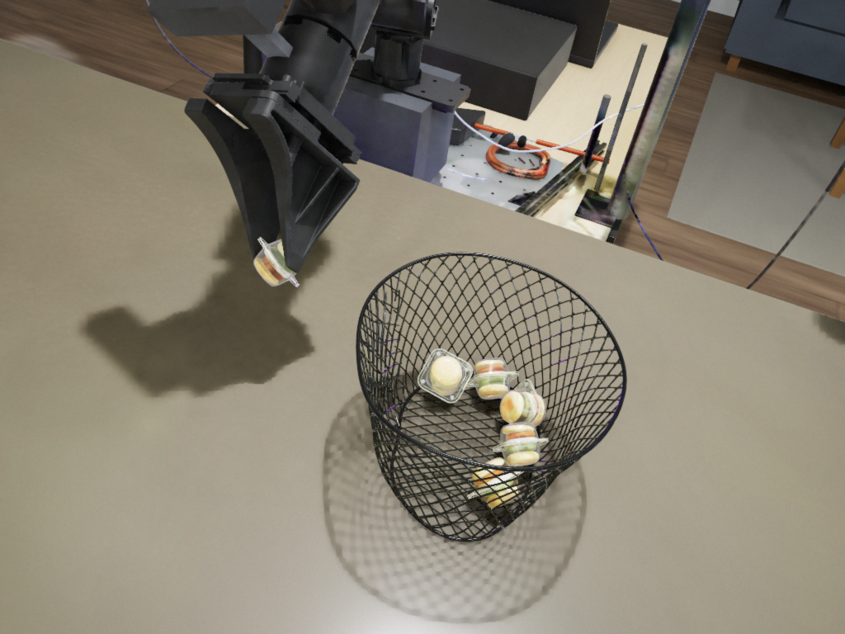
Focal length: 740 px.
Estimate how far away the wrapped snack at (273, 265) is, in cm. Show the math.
True span ≈ 3.7 cm
Endpoints: (261, 237), (281, 283)
Span in the image = √((281 - 261)² + (283 - 237)²) = 50 px
Distance = focal length × true span / span in the image = 740 × 3.7 / 50 = 54.8 cm
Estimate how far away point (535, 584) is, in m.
0.482
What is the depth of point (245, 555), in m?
0.471
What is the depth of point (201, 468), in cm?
51.5
